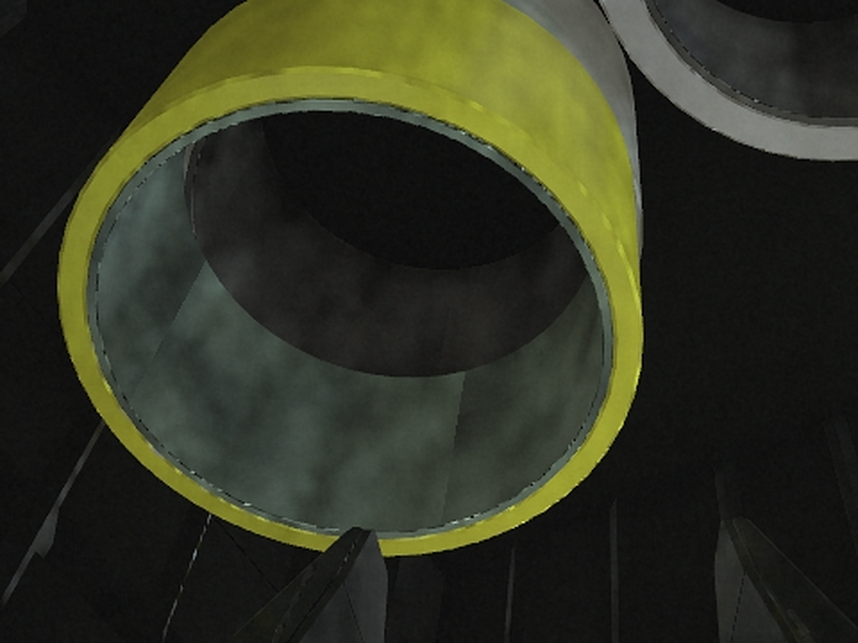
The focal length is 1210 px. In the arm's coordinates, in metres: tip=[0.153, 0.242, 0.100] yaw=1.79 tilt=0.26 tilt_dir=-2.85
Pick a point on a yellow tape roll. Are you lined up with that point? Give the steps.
Yellow tape roll: pixel (151, 381)
Going straight down, the gripper lands at: (567, 60)
Offset right in the image ≈ -0.067 m
Offset up in the image ≈ -0.020 m
Image right, in the arm's axes = (cos(yaw), sin(yaw)) = (cos(1.79), sin(1.79)) = (-0.217, 0.976)
Image up, in the arm's axes = (-sin(yaw), cos(yaw)) = (-0.976, -0.217)
Move = offset right × image right + offset up × image up = -0.067 × (-0.217, 0.976) + (-0.020) × (-0.976, -0.217) = (0.034, -0.061) m
New position = tip + move = (0.153, 0.242) + (0.034, -0.061) = (0.187, 0.181) m
Length of the move = √(0.034² + (-0.061)²) = 0.070 m
Lined up (within 0.02 m)? 0.070 ≥ 0.02, so no
